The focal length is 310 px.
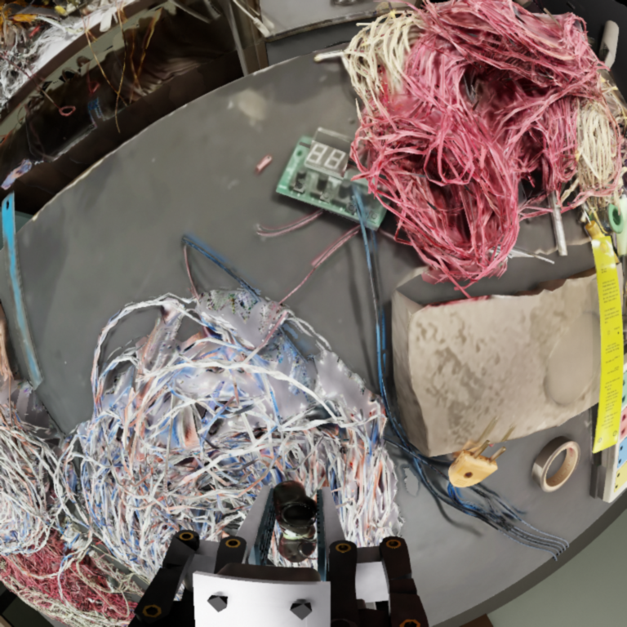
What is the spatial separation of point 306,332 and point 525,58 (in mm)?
254

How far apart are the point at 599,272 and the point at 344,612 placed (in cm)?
28.2

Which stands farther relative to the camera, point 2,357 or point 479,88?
point 2,357

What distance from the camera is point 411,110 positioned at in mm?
162

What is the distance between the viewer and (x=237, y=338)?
0.208m

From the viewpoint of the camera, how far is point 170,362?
19.0 cm

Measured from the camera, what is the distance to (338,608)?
65 mm

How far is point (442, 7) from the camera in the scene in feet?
0.480

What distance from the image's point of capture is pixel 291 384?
0.214 meters

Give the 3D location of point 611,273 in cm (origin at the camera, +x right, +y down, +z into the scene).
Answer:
(25.2, -3.3, 17.9)

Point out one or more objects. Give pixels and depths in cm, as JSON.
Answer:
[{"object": "grey stone slab", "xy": [537, 332], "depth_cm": 20.1}, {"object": "tape roll", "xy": [572, 458], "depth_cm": 23.6}, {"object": "tangled wire coil", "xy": [250, 434], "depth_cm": 18.5}, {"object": "small dark cylinder", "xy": [300, 513], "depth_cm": 15.2}, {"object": "green circuit board", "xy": [330, 177], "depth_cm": 22.0}]

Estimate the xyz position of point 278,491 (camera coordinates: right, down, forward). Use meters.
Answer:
(-0.019, 0.098, 0.154)

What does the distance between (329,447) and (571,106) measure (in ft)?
1.098

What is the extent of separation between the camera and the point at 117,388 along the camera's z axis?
219mm

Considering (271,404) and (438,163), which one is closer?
(438,163)

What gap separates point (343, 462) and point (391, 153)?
8.54 inches

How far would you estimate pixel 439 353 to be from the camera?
8.02 inches

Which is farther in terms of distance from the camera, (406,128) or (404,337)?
(404,337)
